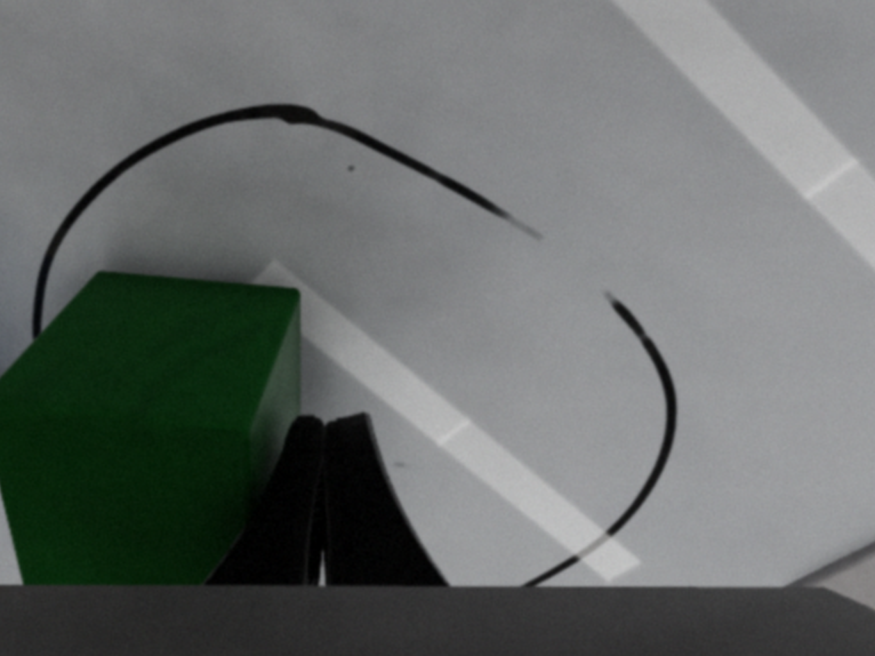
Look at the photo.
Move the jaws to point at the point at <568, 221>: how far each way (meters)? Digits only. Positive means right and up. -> [+0.050, +0.043]
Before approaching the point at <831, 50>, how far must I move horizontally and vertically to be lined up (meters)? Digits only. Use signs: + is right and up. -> [+0.090, +0.079]
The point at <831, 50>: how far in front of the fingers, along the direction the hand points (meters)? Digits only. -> 0.013
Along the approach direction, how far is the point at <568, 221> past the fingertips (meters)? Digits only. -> 0.018
